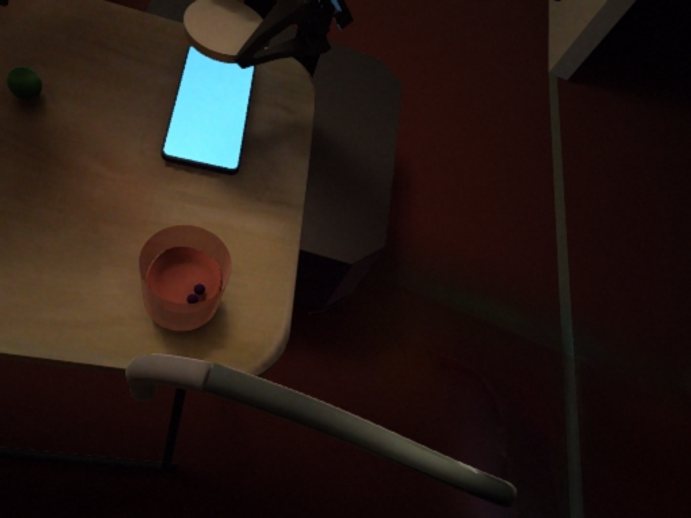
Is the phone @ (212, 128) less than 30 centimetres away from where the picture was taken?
No.
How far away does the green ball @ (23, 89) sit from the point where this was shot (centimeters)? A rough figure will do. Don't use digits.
Forty-eight centimetres.
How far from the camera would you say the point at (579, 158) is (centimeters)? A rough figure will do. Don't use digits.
One hundred eighty-two centimetres.
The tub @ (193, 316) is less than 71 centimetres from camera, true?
Yes.
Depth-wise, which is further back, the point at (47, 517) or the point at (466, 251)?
The point at (466, 251).
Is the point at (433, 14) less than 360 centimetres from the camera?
Yes.
